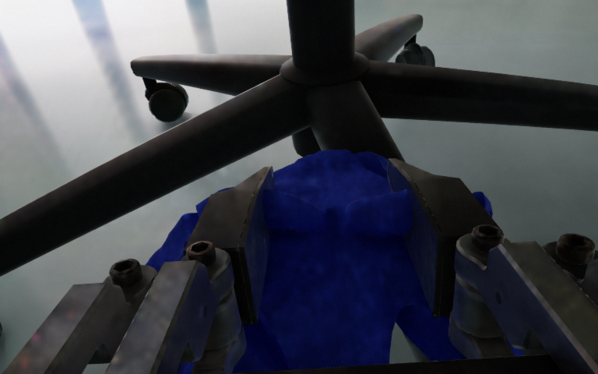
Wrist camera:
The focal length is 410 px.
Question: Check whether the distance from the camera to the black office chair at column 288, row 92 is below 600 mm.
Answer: Yes.

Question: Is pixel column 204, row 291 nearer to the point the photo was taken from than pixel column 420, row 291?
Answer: Yes.

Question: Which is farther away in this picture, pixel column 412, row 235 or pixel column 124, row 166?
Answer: Pixel column 124, row 166.

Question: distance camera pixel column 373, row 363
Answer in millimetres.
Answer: Approximately 111 mm.

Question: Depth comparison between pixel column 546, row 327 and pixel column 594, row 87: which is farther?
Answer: Pixel column 594, row 87.

